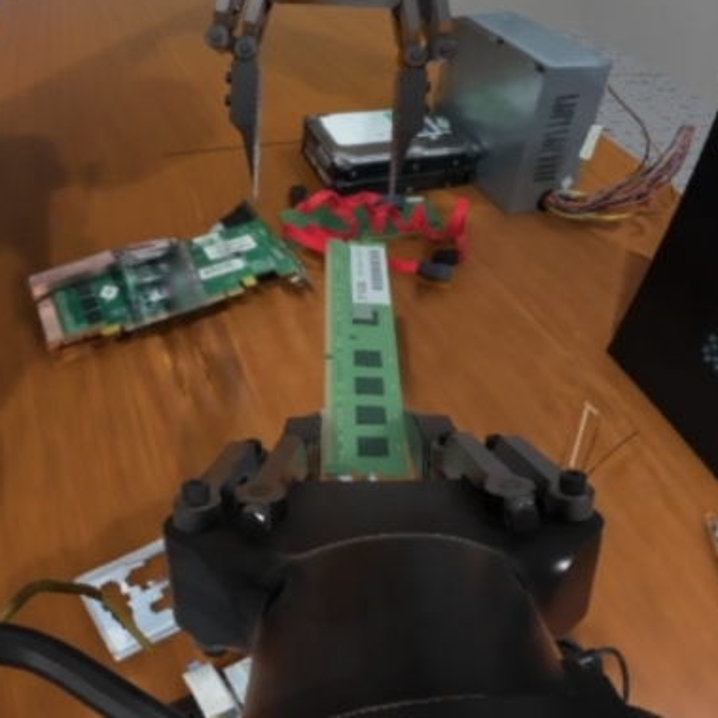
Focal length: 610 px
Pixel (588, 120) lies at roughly 49.7 cm from the camera.
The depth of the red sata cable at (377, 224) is 48.3 cm.
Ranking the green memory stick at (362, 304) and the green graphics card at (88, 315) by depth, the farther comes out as the green graphics card.
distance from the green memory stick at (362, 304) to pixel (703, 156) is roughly 22.4 cm
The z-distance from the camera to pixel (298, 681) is 6.6 cm.
